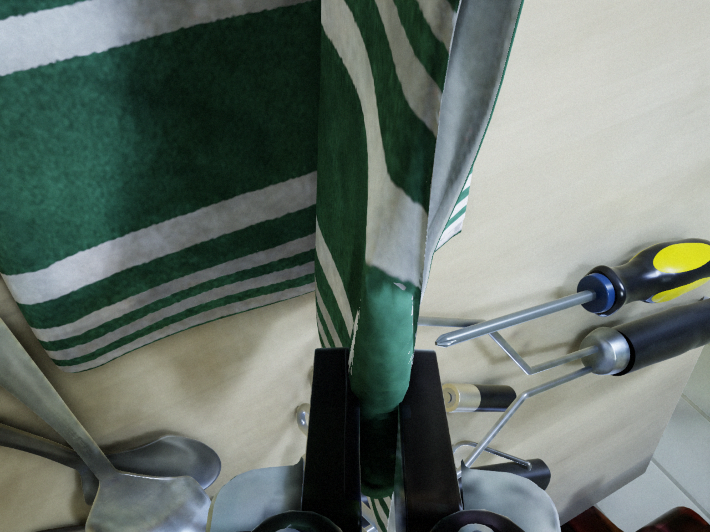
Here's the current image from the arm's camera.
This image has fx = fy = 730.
Q1. Could you estimate how far the black handled masher at (x=651, y=343) is from the camera? Reply in plain English.
A1. From the lens, the black handled masher at (x=651, y=343) is about 403 mm away.

Q2. Could you estimate how far the point at (x=284, y=268) is from the camera? Reply in plain English.
A2. From the lens, the point at (x=284, y=268) is about 247 mm away.

Q3. Could you estimate how far the point at (x=173, y=178) is from the camera? Reply in plain English.
A3. From the lens, the point at (x=173, y=178) is about 203 mm away.

Q4. Could you estimate how far the point at (x=439, y=507) is from the camera? Reply in plain English.
A4. From the lens, the point at (x=439, y=507) is about 87 mm away.

Q5. Could you estimate how far the point at (x=520, y=438) is from the camera? Reply in plain English.
A5. From the lens, the point at (x=520, y=438) is about 458 mm away.

Q6. Could you estimate how far the point at (x=246, y=27) is from the camera? Reply in plain English.
A6. From the lens, the point at (x=246, y=27) is about 187 mm away.

Q7. Check whether the distance from the camera to the point at (x=287, y=286) exceeds 100 mm. (Y/N)
A7. Y

